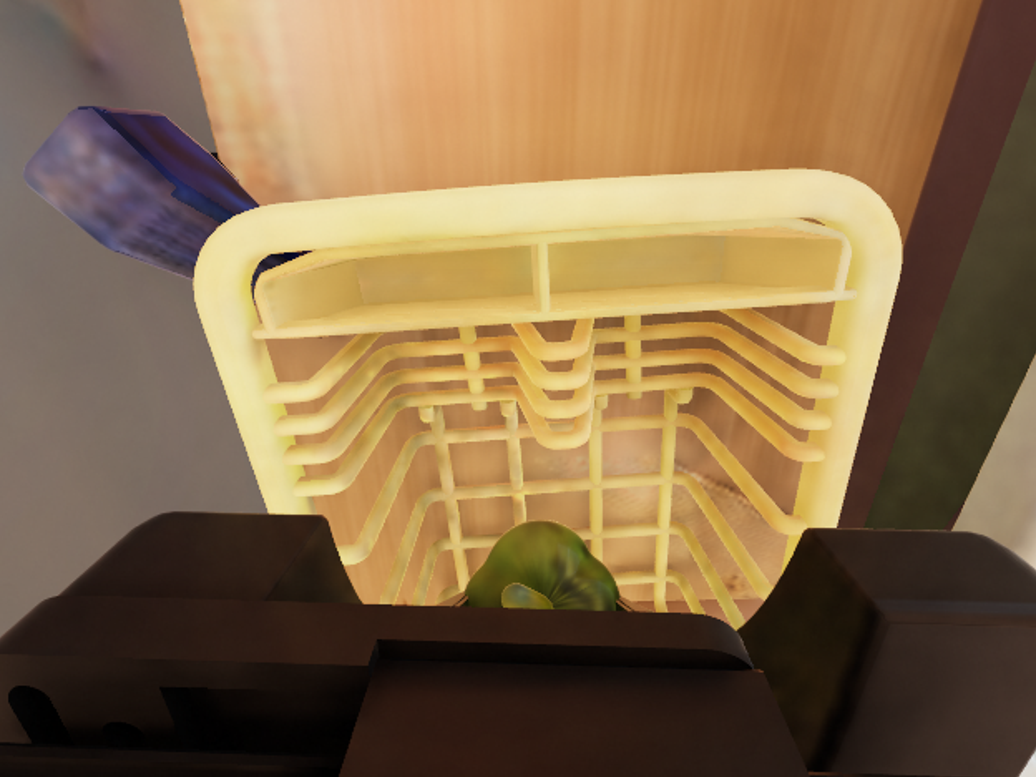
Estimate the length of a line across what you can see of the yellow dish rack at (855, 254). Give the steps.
True span ~ 12.9 cm
Edge pixels: (237, 423), (869, 394)
Apparent span = sqrt((869 - 237)**2 + (423 - 394)**2) = 633 px
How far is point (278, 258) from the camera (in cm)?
11.1
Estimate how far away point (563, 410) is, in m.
0.109
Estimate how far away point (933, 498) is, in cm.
12.1
